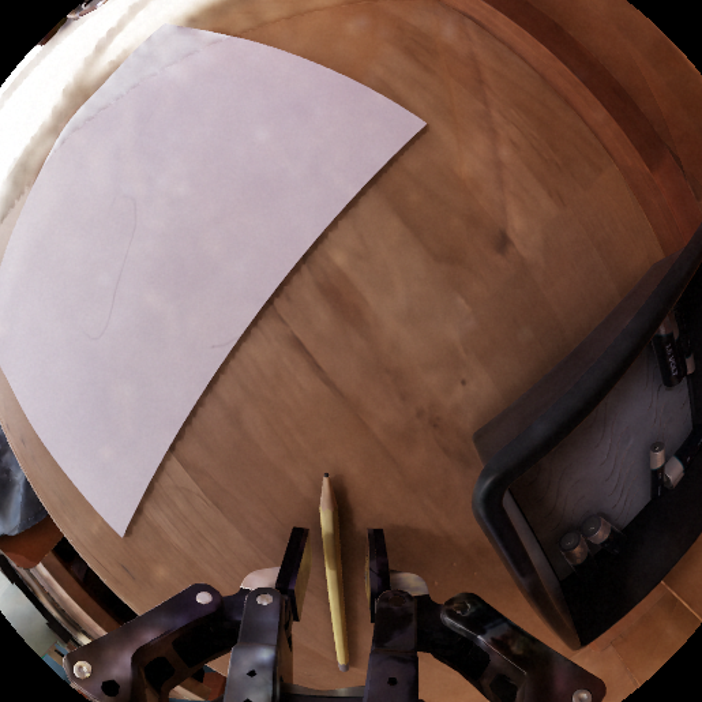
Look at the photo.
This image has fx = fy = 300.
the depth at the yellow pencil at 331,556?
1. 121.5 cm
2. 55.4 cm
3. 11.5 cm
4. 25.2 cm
3. 11.5 cm
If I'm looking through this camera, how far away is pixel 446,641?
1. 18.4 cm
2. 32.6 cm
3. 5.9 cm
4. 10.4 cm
3. 5.9 cm
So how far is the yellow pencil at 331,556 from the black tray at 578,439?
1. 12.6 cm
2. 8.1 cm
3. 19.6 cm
1. 12.6 cm
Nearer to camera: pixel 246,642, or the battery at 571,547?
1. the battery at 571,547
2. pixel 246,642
2. pixel 246,642
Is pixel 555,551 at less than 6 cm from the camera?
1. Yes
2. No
2. No
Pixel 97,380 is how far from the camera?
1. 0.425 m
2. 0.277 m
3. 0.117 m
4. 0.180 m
3. 0.117 m
